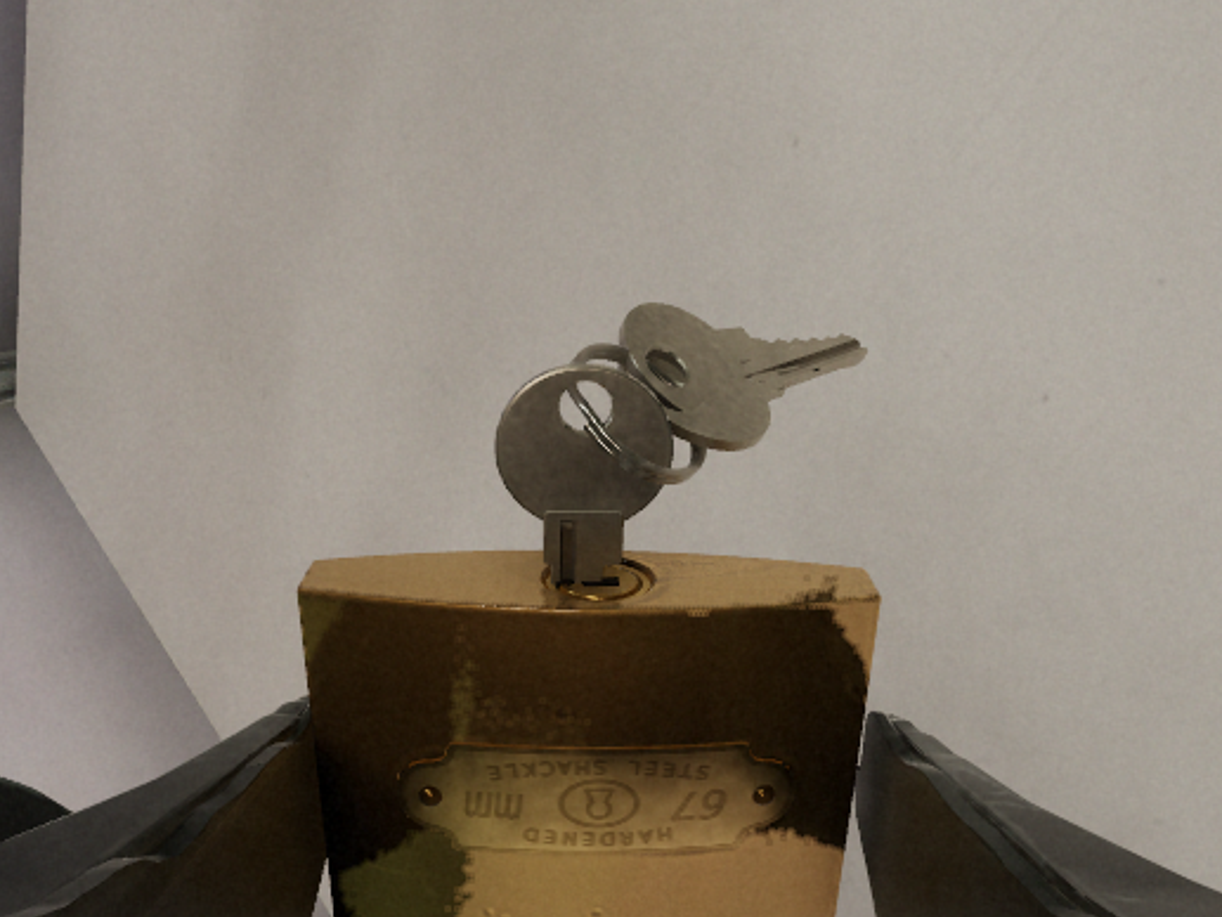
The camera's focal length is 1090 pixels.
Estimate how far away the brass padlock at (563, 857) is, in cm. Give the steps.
Real size: about 6.6 cm
Edge pixels: (326, 857), (843, 857)
Size in the image = 843 - 326 = 517 px
Distance = focal length * real size / size in the image = 1090 * 6.6 / 517 = 13.9 cm
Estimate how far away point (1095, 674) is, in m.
0.266
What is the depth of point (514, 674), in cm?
12.3
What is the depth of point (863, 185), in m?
0.269
